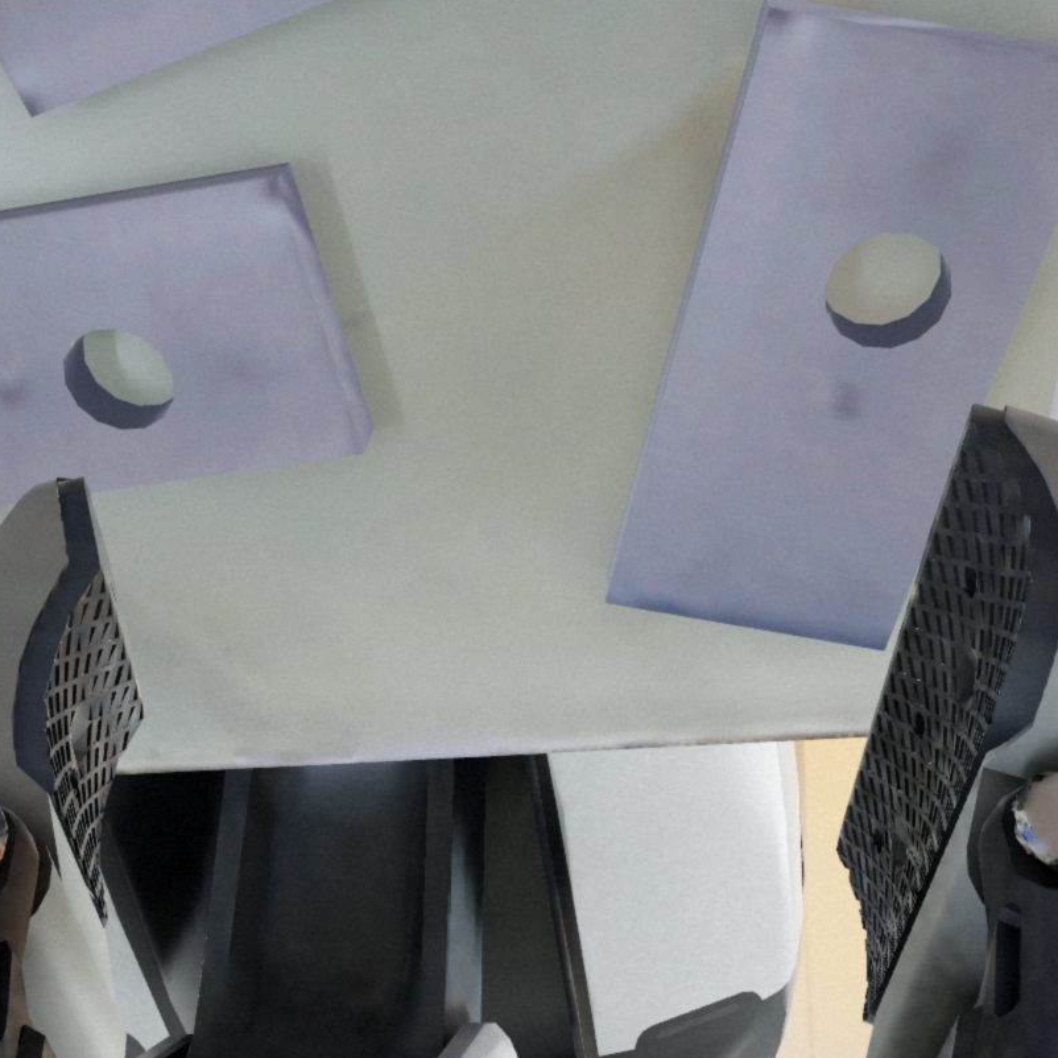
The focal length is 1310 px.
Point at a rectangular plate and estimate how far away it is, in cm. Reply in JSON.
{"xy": [833, 479], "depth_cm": 21.6}
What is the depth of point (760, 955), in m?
0.893
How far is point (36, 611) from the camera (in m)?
0.108
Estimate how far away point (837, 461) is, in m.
0.214
